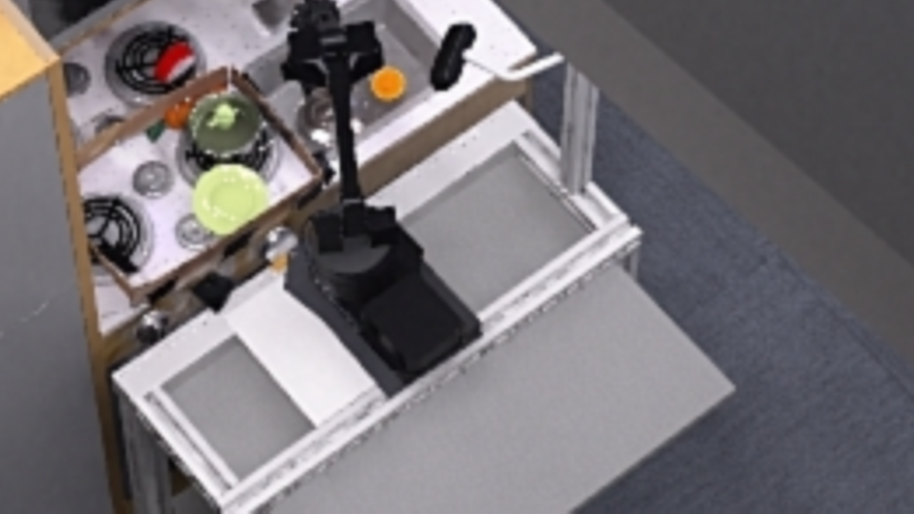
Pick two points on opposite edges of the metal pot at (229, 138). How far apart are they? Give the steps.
Real span ≈ 9.3 cm
Opposite edges: (197, 149), (257, 105)
Span in pixels = √((257 - 197)² + (149 - 105)²) = 74 px
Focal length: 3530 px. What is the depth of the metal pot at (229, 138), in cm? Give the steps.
Depth = focal length × real span / span in pixels = 3530 × 9.3 / 74 = 443.6 cm
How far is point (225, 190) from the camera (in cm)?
433.4
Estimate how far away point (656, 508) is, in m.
4.68
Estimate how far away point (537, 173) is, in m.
4.36
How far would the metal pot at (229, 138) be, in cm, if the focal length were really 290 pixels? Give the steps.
Depth = focal length × real span / span in pixels = 290 × 9.3 / 74 = 36.4 cm
